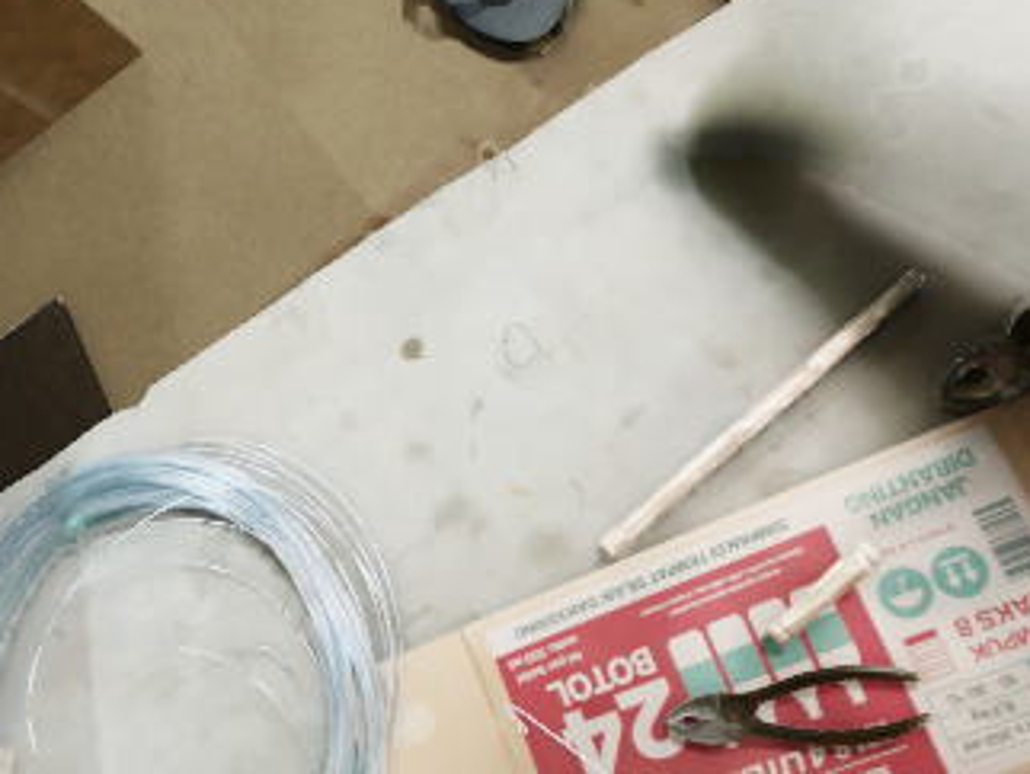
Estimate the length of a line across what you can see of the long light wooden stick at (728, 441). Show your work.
Physical size ≈ 26.9 cm
Edge pixels: (605, 550), (919, 275)
Apparent size = √((919 - 605)² + (550 - 275)²) = 417 px
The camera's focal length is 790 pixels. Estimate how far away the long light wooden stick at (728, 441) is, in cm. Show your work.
Depth = focal length · physical size / apparent size = 790 · 26.9 / 417 = 51.0 cm
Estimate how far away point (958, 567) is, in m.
0.485
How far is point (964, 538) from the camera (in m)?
0.486
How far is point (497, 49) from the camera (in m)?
0.805
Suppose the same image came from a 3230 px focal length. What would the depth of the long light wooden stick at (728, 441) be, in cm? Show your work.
Depth = focal length · physical size / apparent size = 3230 · 26.9 / 417 = 208.4 cm
